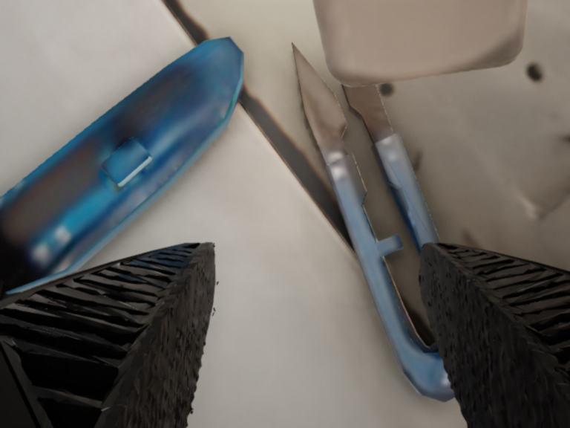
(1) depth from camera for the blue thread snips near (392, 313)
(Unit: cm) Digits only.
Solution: 16.4
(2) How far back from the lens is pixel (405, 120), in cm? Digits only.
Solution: 17.7
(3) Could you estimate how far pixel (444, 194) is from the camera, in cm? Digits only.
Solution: 17.5
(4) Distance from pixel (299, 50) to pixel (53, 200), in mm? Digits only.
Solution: 79
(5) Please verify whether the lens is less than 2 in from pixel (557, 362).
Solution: nope
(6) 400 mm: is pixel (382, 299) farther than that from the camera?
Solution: nope
